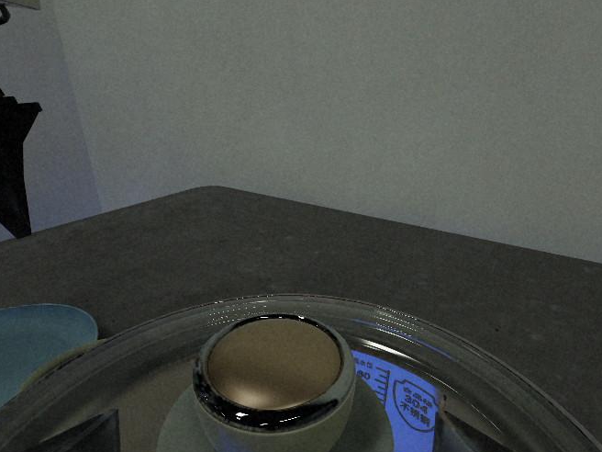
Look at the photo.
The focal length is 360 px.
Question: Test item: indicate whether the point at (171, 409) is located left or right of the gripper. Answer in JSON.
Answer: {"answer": "left"}

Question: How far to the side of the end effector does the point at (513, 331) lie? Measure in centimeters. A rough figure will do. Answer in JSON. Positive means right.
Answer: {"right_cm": 25}

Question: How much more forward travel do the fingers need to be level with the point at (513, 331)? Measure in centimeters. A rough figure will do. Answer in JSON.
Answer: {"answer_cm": 33}

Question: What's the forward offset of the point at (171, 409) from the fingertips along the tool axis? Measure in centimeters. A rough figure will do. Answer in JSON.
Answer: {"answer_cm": 4}

